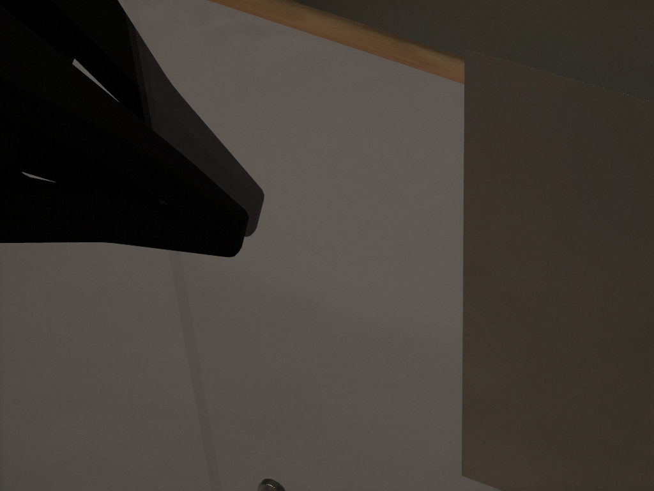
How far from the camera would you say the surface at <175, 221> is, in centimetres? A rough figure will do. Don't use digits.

Forty-three centimetres

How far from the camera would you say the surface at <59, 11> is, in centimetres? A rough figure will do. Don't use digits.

Forty-three centimetres

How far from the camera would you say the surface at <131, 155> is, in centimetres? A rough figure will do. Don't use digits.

Forty-two centimetres

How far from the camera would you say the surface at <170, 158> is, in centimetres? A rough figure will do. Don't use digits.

Forty-two centimetres

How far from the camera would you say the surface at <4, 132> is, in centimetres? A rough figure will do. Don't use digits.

Forty-four centimetres

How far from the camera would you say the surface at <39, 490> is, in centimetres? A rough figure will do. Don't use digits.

Fifty-seven centimetres

